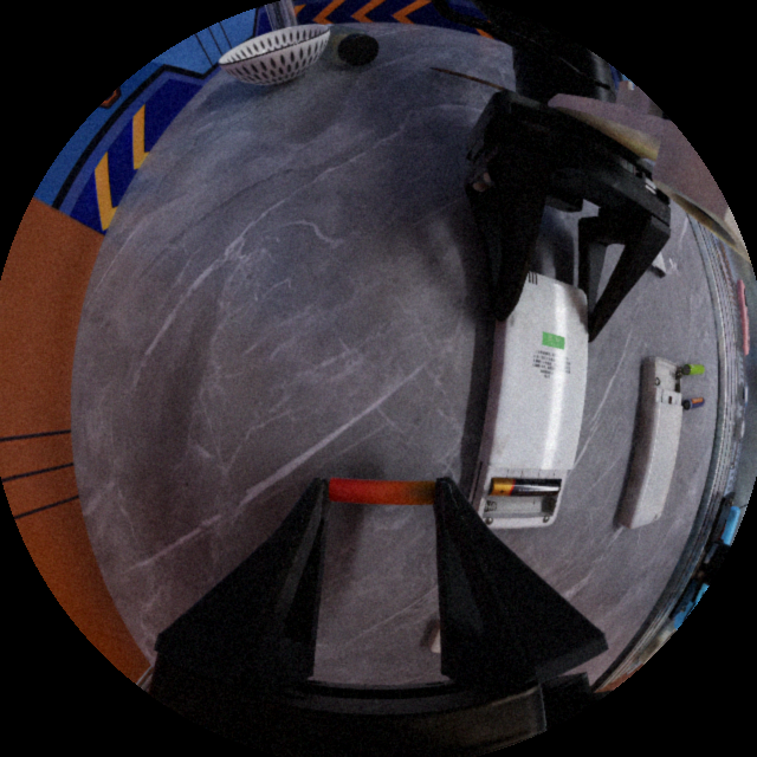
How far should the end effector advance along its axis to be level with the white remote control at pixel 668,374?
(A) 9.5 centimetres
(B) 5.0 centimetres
(B) 5.0 centimetres
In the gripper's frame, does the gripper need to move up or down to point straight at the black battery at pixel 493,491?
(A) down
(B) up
(A) down
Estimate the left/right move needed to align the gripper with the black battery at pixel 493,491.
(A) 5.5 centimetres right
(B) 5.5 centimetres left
(A) 5.5 centimetres right
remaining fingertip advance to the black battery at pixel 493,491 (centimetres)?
1.1 centimetres.
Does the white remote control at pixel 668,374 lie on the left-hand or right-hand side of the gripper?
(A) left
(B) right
(B) right
